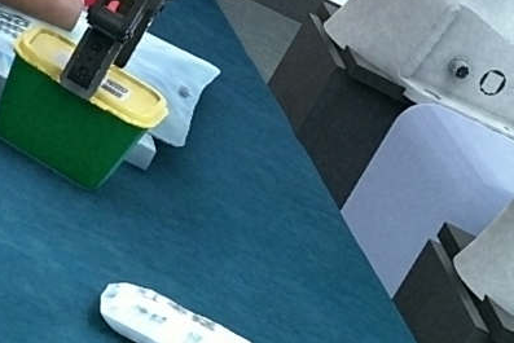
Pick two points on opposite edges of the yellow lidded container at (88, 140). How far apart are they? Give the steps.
Real size ≈ 8.0 cm
Edges: (1, 91), (121, 162)
Size in the image = √((121 - 1)² + (162 - 91)²) = 139 px
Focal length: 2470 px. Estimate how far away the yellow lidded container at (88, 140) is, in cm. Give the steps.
Depth = focal length · real size / size in the image = 2470 · 8.0 / 139 = 142.2 cm
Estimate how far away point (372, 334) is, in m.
1.451
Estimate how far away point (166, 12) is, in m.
1.917
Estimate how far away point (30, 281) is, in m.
1.254
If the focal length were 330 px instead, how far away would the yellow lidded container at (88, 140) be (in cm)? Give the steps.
Depth = focal length · real size / size in the image = 330 · 8.0 / 139 = 19.0 cm
